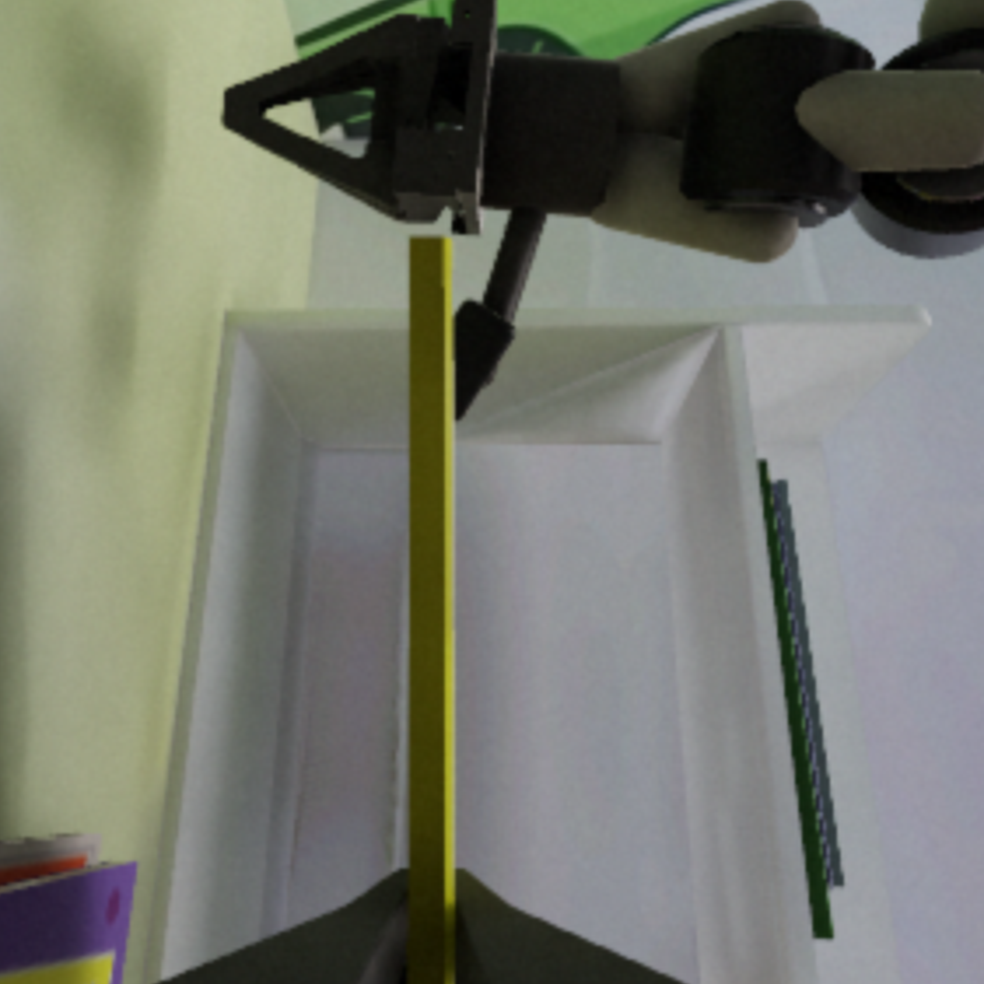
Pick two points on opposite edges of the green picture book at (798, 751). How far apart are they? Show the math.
Actual size ≈ 21.4 cm
Edges: (758, 459), (824, 938)
Apparent size = √((824 − 758)² + (938 − 459)²) = 484 px
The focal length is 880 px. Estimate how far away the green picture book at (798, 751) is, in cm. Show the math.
Depth = focal length × actual size ÷ apparent size = 880 × 21.4 ÷ 484 = 38.9 cm
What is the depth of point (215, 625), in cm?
44.5
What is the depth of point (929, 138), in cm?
26.0
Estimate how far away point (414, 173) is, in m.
0.287
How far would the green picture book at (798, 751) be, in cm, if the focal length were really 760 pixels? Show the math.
Depth = focal length × actual size ÷ apparent size = 760 × 21.4 ÷ 484 = 33.6 cm
